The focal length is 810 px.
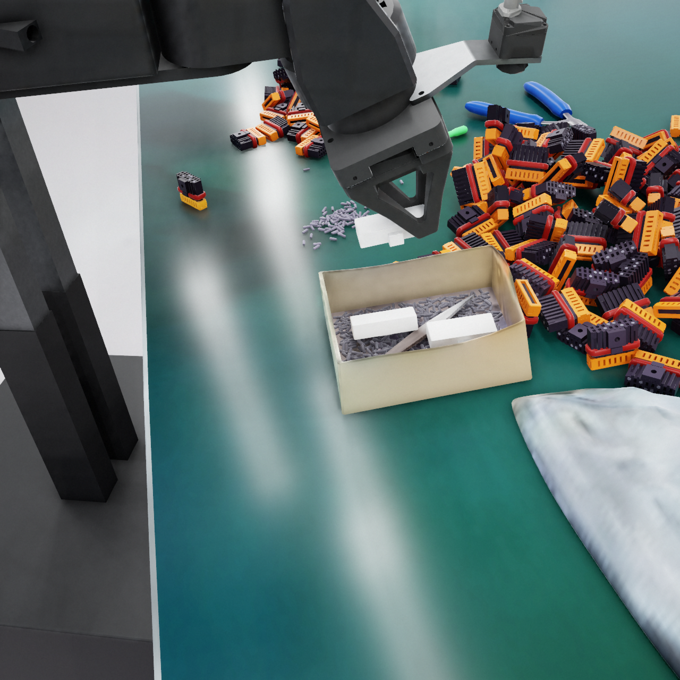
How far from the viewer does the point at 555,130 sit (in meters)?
0.762

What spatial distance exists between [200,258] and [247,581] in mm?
358

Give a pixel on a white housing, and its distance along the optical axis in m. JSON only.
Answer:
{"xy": [396, 324], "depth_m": 0.593}

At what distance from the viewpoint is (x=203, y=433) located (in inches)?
21.61

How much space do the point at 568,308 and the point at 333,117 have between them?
242 millimetres

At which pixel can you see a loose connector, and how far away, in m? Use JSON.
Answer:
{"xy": [254, 135], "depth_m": 0.911}

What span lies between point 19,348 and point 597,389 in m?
0.857

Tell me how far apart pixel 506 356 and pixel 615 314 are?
89 mm

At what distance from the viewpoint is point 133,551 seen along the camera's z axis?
123.2 centimetres

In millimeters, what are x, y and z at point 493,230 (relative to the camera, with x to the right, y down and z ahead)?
(134, -96, 709)

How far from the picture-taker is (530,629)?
1.348 ft

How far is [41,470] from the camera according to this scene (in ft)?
4.560

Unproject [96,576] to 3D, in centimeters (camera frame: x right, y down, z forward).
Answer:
(-36.1, 35.0, 120.3)

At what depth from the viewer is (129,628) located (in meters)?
1.127

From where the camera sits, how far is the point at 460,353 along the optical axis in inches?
21.39

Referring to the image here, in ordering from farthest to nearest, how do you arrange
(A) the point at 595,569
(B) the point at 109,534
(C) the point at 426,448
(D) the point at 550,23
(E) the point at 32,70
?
(B) the point at 109,534 → (D) the point at 550,23 → (C) the point at 426,448 → (A) the point at 595,569 → (E) the point at 32,70

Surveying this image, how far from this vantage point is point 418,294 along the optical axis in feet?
2.097

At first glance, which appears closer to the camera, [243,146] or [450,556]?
[450,556]

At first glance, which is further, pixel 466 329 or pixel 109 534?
pixel 109 534
